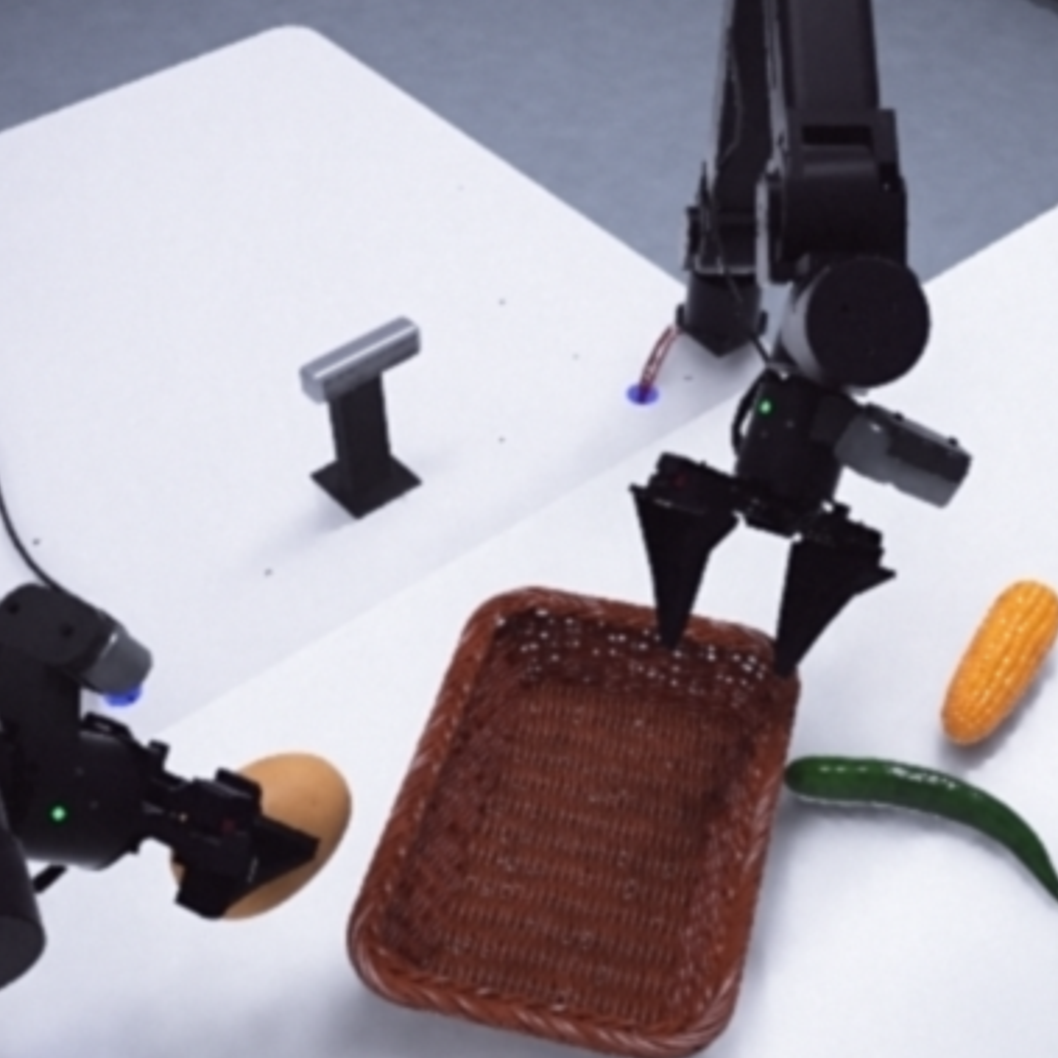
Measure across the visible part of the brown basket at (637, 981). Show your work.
Physical span ~ 20.6 cm
Opposite edges: (402, 782), (767, 858)
Span in the image = sqrt((767 - 402)**2 + (858 - 782)**2) = 373 px
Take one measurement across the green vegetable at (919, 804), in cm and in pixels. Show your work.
Physical span ~ 15.5 cm
Opposite edges: (801, 756), (1049, 857)
Span in the image = sqrt((1049 - 801)**2 + (857 - 756)**2) = 268 px
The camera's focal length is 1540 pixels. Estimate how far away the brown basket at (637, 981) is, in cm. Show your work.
Depth = focal length * physical span / span in the image = 1540 * 20.6 / 373 = 85.1 cm
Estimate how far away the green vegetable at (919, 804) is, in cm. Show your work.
Depth = focal length * physical span / span in the image = 1540 * 15.5 / 268 = 89.1 cm
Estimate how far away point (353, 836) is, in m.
0.917
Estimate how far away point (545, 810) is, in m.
0.918
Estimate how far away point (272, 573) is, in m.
1.074
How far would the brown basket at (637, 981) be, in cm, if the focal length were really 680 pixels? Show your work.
Depth = focal length * physical span / span in the image = 680 * 20.6 / 373 = 37.6 cm
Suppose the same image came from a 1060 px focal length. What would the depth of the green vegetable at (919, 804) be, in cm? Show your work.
Depth = focal length * physical span / span in the image = 1060 * 15.5 / 268 = 61.3 cm
